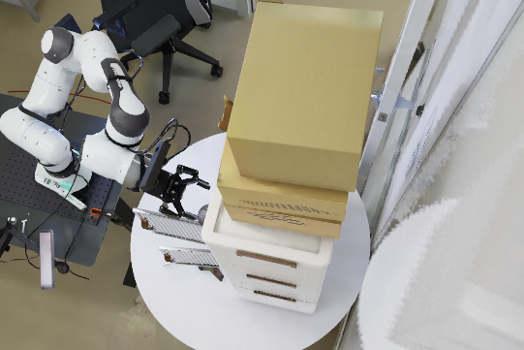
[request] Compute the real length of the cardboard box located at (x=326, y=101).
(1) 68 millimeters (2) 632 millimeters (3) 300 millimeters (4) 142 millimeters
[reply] (3) 300 millimeters
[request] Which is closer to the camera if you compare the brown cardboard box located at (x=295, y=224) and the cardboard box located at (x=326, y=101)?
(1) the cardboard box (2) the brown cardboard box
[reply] (1) the cardboard box
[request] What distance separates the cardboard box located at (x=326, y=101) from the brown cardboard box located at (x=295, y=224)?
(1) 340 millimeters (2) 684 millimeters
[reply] (1) 340 millimeters
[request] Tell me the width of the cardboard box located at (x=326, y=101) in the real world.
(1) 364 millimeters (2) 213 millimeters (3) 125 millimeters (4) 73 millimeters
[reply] (2) 213 millimeters
